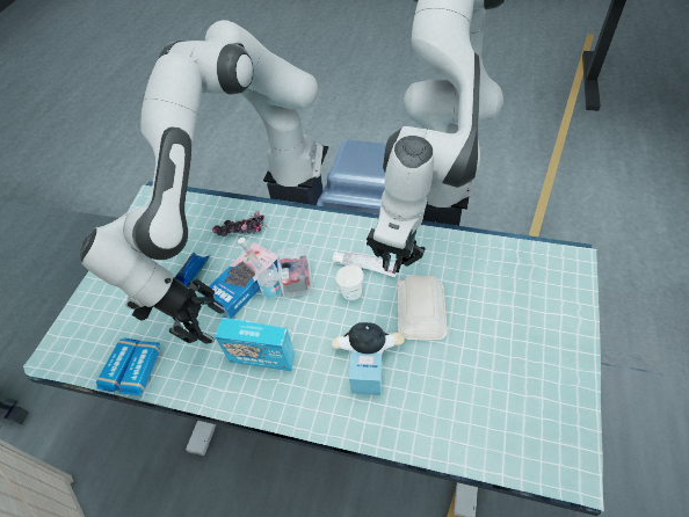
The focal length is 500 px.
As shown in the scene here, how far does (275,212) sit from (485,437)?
895 mm

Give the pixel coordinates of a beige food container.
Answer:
(413, 310)

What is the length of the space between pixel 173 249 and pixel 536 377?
875 millimetres

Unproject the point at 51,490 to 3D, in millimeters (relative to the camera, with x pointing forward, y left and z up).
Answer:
(1651, 955, -758)

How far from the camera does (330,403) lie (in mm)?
1197

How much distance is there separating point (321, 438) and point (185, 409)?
0.34m

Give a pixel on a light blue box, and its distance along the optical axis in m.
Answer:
(358, 378), 1.142 m

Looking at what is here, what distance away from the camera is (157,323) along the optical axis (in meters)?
1.37

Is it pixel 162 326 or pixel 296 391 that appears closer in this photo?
pixel 296 391

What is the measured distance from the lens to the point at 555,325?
128.3 centimetres

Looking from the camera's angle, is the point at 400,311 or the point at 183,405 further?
the point at 400,311

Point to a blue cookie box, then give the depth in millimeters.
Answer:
(251, 350), 1202 millimeters

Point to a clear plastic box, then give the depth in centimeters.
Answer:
[291, 271], 134.4 centimeters

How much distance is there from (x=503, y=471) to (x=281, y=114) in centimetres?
111.3

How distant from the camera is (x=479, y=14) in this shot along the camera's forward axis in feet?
3.75

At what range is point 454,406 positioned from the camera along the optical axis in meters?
1.17

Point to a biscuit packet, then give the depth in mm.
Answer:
[149, 356], 1270 mm

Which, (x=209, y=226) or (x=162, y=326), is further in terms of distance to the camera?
(x=209, y=226)

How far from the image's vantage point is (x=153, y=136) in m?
0.99

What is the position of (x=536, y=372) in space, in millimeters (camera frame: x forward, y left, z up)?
(1210, -462, -275)

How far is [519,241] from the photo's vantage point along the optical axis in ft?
4.77

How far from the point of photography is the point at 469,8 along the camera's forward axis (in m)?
0.95
